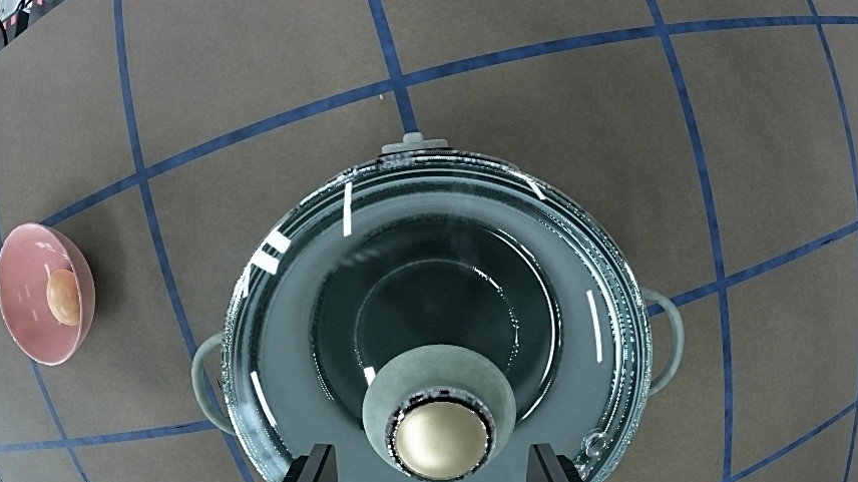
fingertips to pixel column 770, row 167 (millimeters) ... 418
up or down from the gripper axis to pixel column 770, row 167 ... up
